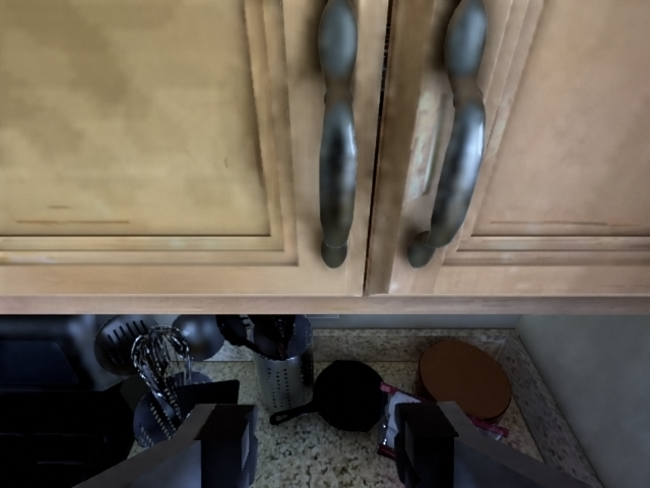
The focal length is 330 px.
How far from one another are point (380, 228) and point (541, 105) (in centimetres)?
9.5

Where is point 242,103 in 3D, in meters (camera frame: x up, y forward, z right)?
(0.064, 0.153, -0.038)

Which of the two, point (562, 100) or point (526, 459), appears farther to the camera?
point (562, 100)

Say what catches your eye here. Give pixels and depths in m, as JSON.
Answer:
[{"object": "whisk", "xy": [160, 332], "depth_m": 0.503}, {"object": "dark utensil", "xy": [274, 333], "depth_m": 0.548}, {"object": "stove grate", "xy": [99, 432], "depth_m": 0.592}]

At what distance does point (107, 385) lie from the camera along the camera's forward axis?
1.869 feet

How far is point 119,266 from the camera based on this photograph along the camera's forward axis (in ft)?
0.65

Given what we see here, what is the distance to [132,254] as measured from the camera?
19.6 cm

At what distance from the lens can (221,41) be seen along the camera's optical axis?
0.14 m

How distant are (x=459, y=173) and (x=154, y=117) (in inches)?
5.44

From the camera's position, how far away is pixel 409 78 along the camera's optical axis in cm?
14.2

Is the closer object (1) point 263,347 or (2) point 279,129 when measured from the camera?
(2) point 279,129

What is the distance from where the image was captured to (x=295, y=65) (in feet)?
0.44

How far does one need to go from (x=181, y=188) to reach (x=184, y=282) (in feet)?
0.20

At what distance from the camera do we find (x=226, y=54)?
0.14 meters

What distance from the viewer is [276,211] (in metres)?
0.18

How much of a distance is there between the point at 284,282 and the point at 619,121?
189mm

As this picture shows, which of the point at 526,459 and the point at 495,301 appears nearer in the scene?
the point at 526,459

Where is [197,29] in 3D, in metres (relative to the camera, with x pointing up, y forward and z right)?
(0.087, 0.136, -0.052)
